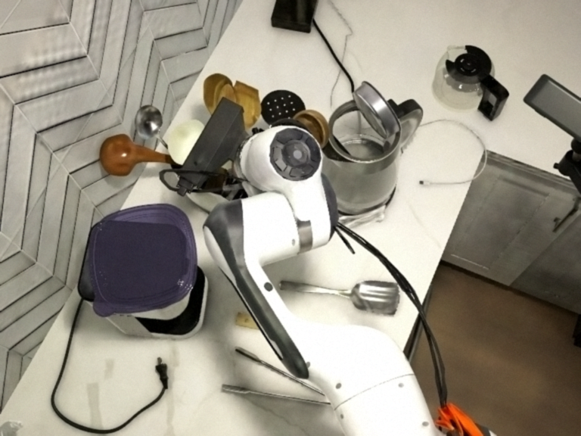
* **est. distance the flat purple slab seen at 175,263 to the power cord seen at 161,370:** 28cm
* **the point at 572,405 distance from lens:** 213cm
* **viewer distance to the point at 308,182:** 89cm
